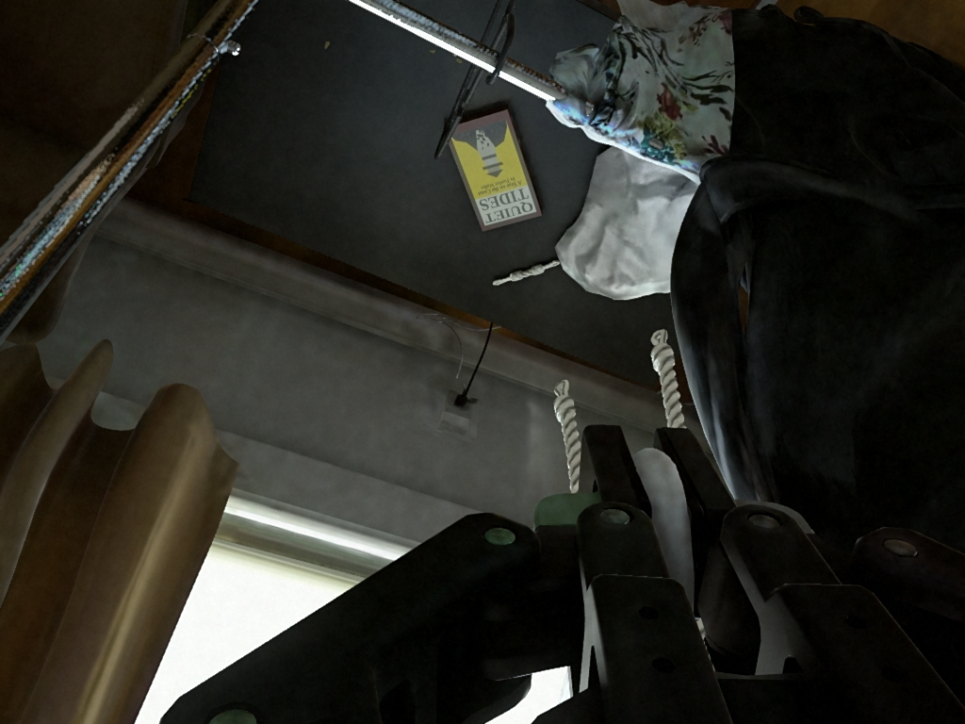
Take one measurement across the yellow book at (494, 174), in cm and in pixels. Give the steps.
Actual size: about 18.9 cm
Endpoints: (475, 114), (510, 223)
Size in the image = sqrt((510 - 475)^2 + (223 - 114)^2) = 114 px
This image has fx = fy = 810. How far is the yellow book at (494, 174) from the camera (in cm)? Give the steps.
Depth = focal length * actual size / size in the image = 810 * 18.9 / 114 = 134.3 cm
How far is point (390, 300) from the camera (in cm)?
200.8
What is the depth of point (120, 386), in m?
1.533
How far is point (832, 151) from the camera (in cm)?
80.4
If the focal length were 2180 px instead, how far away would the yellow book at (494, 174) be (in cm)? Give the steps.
Depth = focal length * actual size / size in the image = 2180 * 18.9 / 114 = 361.4 cm
